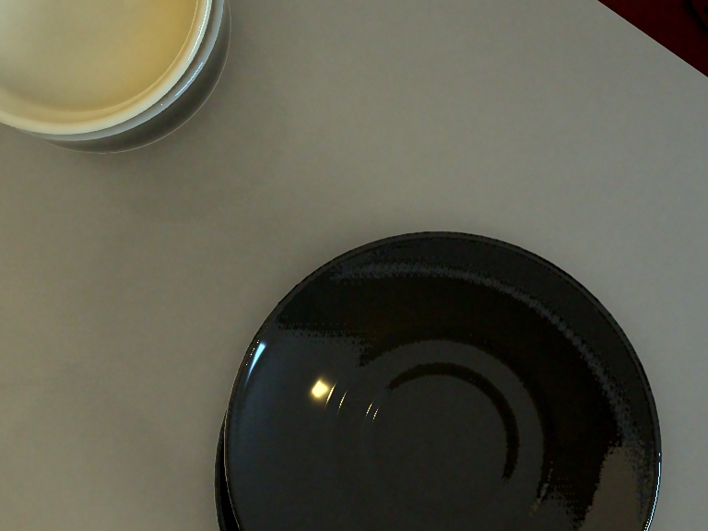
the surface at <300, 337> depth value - 33 centimeters
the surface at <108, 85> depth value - 35 centimeters
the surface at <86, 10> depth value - 35 centimeters
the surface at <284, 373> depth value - 33 centimeters
